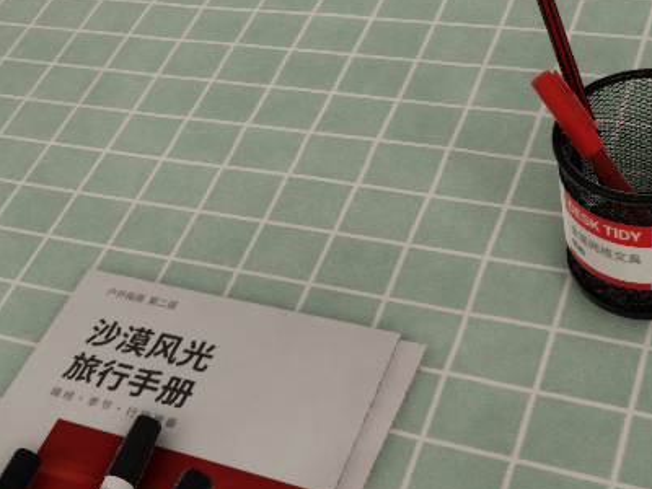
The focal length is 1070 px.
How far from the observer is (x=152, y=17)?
2.686 feet

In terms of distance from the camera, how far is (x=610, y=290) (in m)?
0.546

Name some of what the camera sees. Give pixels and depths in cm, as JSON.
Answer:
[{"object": "red capped pen", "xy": [579, 118], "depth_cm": 51.0}, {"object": "long dark red rod", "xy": [556, 33], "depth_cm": 51.2}, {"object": "black mesh pen holder", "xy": [631, 268], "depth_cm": 52.2}]

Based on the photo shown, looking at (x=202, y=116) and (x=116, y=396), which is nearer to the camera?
(x=116, y=396)

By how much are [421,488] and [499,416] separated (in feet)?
0.176

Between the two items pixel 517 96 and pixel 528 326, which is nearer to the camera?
pixel 528 326

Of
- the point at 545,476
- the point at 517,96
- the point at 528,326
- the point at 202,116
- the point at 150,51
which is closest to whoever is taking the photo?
the point at 545,476

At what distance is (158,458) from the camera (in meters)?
0.557

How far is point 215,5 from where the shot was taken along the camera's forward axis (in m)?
0.810

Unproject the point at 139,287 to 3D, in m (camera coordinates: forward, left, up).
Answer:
(0.636, 0.111, -0.026)

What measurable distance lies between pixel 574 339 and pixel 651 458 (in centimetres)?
7.6

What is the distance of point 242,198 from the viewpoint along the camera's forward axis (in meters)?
0.672

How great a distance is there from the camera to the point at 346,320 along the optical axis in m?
0.594

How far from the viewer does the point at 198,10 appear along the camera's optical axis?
0.811 meters

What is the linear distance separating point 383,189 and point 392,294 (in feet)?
0.262

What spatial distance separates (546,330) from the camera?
56.2cm

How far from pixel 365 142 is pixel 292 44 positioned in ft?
0.400

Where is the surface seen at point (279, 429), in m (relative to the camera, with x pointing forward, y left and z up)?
(0.553, 0.024, -0.095)
